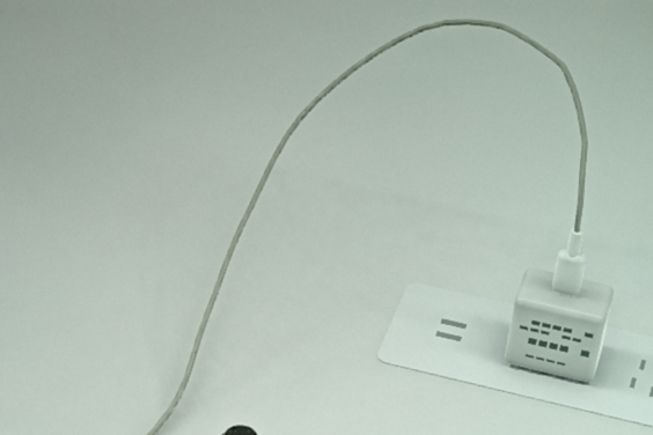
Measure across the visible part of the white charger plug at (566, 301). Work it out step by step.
Actual span ≈ 3.6 cm
Edges: (517, 290), (609, 311)
Apparent span = sqrt((609 - 517)^2 + (311 - 290)^2) = 94 px
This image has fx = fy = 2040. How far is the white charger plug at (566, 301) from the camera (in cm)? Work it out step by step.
Depth = focal length * actual span / apparent span = 2040 * 3.6 / 94 = 78.1 cm
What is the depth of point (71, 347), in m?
0.80
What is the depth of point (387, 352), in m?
0.81
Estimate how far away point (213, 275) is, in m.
0.85
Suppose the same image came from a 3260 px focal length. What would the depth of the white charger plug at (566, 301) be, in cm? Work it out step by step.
Depth = focal length * actual span / apparent span = 3260 * 3.6 / 94 = 124.9 cm
